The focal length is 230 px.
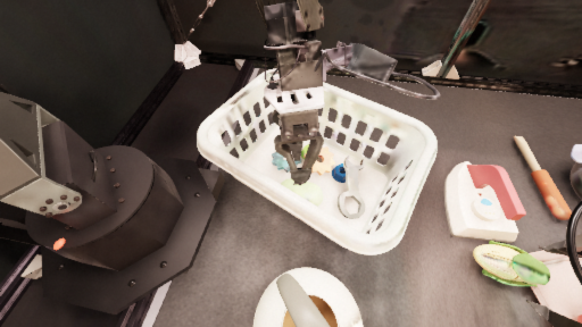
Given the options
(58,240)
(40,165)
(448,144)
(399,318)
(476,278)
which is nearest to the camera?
(40,165)

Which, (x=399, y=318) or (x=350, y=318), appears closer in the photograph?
(x=350, y=318)

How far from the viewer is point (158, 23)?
19.86 inches

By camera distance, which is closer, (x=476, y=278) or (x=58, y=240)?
(x=58, y=240)

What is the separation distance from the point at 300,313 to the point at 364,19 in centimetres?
51.3

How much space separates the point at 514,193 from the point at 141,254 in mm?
457

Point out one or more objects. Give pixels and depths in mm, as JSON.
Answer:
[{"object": "toy screwdriver", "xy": [551, 196], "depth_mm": 351}, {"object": "white laundry basket", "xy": [418, 148], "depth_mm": 309}]

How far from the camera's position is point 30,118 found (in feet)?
0.637

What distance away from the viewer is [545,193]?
0.359 metres

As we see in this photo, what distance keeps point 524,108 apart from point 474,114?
0.109 metres

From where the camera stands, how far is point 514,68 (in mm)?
492

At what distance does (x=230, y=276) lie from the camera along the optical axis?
12.25 inches

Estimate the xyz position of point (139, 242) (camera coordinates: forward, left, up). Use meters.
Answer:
(0.255, 0.165, -0.086)

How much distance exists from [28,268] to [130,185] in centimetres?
20.6

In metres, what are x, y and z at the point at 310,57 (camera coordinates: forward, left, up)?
(0.243, -0.021, 0.110)

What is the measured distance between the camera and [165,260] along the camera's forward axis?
0.277m

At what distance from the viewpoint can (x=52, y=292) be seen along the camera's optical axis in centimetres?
25.9

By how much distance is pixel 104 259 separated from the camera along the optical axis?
9.52 inches
